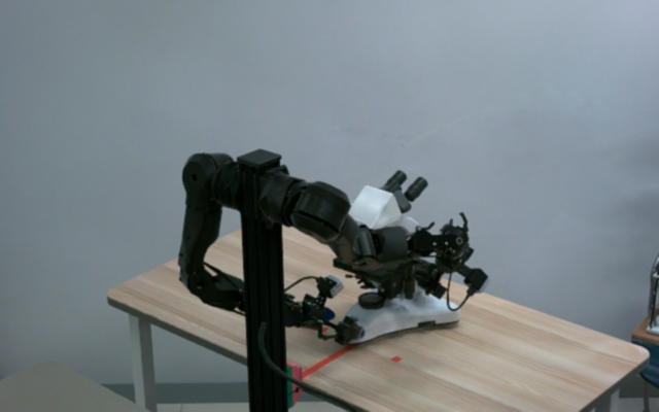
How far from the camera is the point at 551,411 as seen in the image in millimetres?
2792

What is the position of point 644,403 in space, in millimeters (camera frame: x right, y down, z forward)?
(944, 592, 4028)

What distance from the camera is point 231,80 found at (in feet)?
12.484

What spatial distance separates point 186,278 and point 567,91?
1.490 metres

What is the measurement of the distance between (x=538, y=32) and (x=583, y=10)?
5.38 inches

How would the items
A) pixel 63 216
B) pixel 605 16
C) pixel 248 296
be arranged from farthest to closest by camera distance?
pixel 63 216, pixel 605 16, pixel 248 296

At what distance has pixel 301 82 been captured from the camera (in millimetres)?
3807

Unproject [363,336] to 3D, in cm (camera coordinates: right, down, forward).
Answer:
(7.7, 29.2, 300.9)

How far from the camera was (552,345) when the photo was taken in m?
3.050

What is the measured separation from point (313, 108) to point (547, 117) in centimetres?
67.0

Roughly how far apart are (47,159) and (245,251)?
135.2 centimetres

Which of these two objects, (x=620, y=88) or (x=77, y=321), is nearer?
(x=620, y=88)

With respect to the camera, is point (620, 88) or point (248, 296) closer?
point (248, 296)

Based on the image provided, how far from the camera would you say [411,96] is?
3822 mm

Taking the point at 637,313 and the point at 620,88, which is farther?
the point at 637,313

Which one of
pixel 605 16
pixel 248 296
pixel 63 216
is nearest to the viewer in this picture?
pixel 248 296

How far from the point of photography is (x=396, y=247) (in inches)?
109.65

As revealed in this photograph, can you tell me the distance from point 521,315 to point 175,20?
1.299m

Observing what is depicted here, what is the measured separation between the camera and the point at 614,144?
387.8 centimetres

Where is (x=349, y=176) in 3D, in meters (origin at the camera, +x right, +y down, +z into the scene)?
(0.059, -0.086, 3.919)

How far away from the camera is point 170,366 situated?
4.169m

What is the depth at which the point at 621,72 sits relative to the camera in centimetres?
379.3

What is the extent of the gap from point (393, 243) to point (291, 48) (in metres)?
1.137
